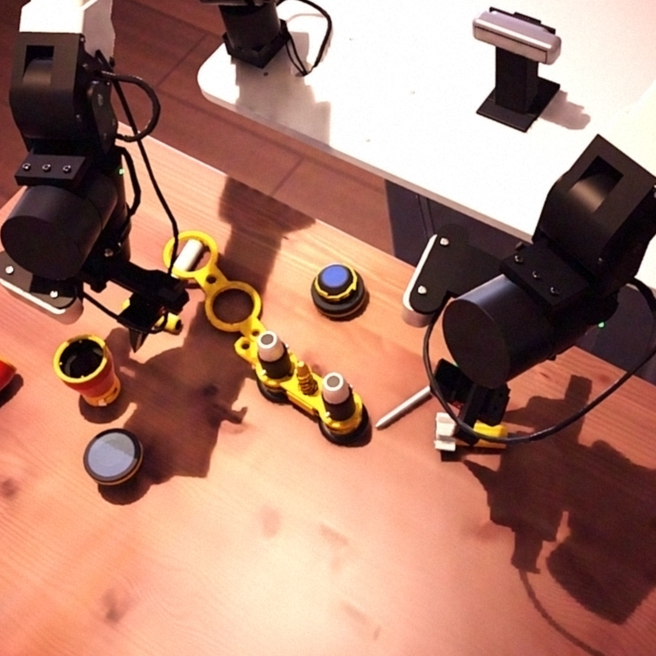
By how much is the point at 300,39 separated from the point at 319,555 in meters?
0.61

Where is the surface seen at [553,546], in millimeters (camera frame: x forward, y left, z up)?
(842, -186, -180)

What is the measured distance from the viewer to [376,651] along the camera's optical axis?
2.680 feet

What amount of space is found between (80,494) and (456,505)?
33.7 centimetres

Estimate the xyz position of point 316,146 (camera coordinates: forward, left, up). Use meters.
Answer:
(1.098, 0.013, 0.195)

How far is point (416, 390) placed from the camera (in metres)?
0.94

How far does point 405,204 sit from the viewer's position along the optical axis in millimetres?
1382

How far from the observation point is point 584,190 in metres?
0.61

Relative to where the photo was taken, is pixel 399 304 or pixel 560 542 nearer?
pixel 560 542

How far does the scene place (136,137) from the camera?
744 millimetres

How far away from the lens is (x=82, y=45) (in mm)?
708

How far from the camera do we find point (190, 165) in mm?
1116

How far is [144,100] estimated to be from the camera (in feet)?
7.33

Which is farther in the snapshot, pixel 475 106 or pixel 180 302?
pixel 475 106

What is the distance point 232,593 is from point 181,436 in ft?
0.52

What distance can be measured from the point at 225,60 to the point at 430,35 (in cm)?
23.4

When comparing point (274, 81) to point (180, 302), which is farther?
point (274, 81)
